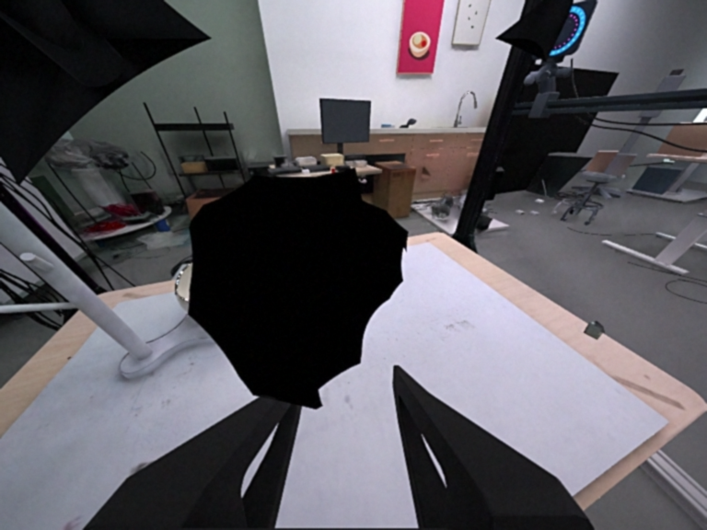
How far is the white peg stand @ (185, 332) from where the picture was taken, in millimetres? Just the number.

360

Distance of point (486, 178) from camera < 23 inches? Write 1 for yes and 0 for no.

0

